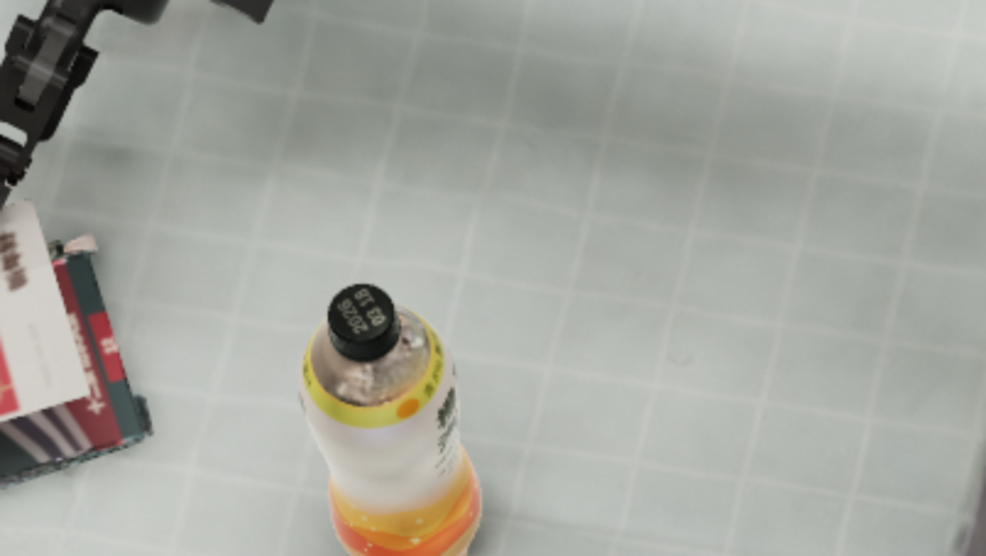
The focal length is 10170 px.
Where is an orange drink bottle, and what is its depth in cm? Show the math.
Position in the image: (378, 495)
Edge pixels: (325, 462), (457, 433)
Apparent span = √((457 - 325)² + (462 - 433)²) = 135 px
True span ≈ 5.7 cm
Depth = focal length · true span / apparent span = 10170 · 5.7 / 135 = 429.4 cm
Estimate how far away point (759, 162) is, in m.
4.511
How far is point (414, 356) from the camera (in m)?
4.283
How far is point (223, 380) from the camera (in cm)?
448.5
